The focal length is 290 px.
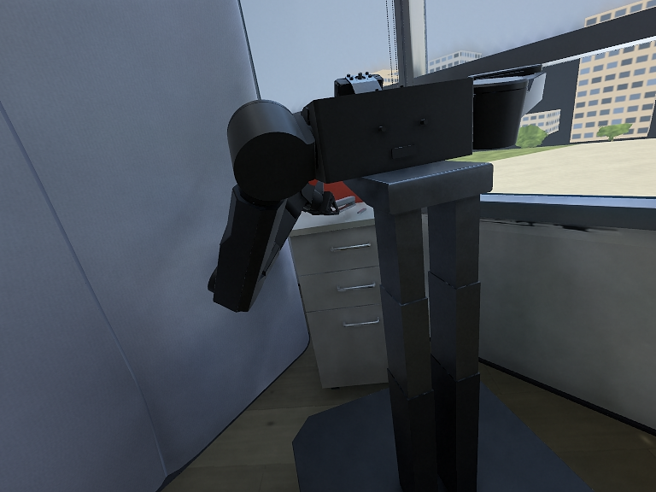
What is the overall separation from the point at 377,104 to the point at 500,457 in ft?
2.778

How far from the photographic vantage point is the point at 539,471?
0.668 m

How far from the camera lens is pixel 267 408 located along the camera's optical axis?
1.253 meters

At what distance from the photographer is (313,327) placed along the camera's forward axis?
1121mm

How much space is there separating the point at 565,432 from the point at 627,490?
0.179 metres

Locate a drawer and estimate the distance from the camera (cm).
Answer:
[329, 286], 105.5 cm

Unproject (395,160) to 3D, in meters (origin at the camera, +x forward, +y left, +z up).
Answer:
(0.457, -0.107, 0.135)

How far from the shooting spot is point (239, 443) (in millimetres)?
1123

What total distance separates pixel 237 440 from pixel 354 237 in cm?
91.5

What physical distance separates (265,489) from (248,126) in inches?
44.01

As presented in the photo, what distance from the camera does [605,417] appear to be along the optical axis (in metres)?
1.002

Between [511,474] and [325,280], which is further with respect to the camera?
[325,280]

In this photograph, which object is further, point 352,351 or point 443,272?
point 352,351

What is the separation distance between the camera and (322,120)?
16.18 inches

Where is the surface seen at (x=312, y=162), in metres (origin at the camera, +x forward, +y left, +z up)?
(0.446, 0.024, 0.127)

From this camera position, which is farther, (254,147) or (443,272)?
(443,272)

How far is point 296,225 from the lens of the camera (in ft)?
3.312

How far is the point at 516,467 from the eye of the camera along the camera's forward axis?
68.2 cm
